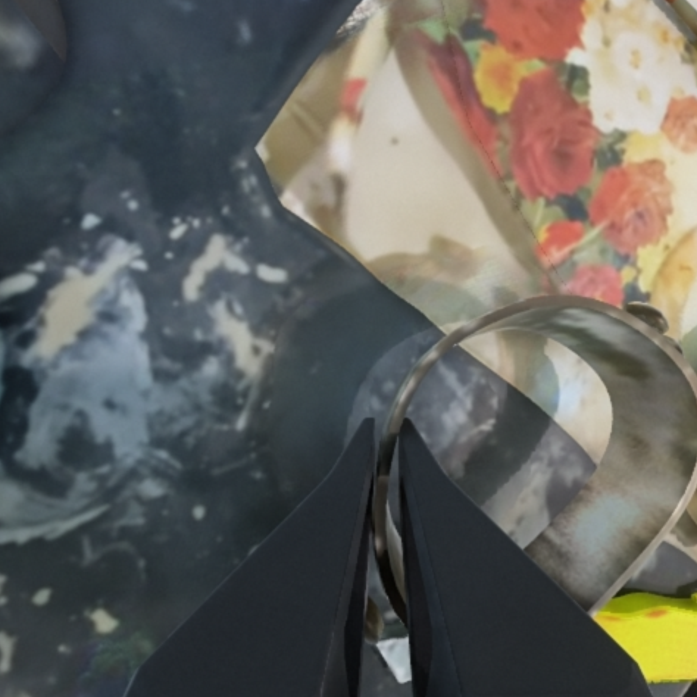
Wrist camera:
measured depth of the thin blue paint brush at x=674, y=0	0.135 meters.
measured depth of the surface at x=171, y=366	0.132 meters.
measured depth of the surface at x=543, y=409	0.142 meters.
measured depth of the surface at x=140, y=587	0.133 meters.
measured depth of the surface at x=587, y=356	0.122 meters.
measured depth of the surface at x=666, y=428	0.106 meters.
